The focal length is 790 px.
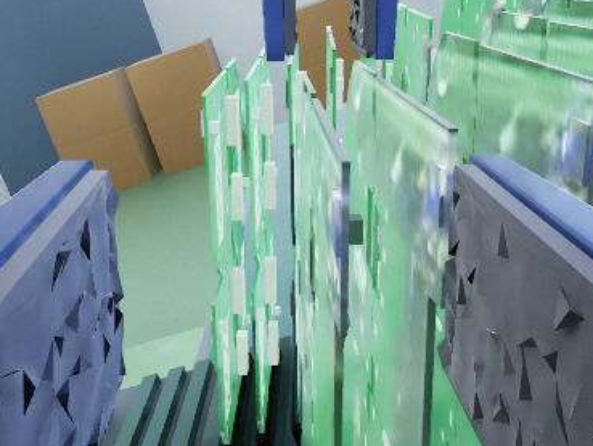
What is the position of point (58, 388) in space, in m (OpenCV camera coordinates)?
(-0.019, 0.013, 0.063)

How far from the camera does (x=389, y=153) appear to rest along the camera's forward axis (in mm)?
165

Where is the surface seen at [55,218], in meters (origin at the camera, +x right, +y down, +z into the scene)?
(-0.021, 0.000, 0.068)

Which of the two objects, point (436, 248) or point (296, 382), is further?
point (296, 382)

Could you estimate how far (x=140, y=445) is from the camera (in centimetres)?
39.8

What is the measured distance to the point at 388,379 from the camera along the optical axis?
17.4 cm

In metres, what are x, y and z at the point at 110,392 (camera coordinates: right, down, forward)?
(-0.019, 0.018, 0.081)

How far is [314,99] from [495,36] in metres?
0.07

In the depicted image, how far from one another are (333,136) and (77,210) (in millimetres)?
71

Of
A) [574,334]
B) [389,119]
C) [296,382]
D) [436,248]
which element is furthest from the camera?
[296,382]

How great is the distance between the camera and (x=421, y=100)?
28.5 centimetres

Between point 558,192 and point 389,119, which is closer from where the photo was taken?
point 558,192

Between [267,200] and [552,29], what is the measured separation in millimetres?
198

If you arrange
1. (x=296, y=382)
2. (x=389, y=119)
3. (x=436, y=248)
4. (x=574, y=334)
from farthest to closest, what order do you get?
(x=296, y=382) > (x=389, y=119) > (x=436, y=248) > (x=574, y=334)

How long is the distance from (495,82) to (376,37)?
1.05 inches

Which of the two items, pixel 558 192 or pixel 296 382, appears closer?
pixel 558 192

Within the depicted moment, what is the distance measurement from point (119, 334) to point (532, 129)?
8.6 centimetres

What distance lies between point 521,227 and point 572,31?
0.11 m

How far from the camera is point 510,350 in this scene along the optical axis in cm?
6.8

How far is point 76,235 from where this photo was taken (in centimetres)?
6.8

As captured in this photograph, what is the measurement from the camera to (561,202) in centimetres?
6.9

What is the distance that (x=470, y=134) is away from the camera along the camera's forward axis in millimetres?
187

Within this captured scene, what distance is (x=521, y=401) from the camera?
66 millimetres
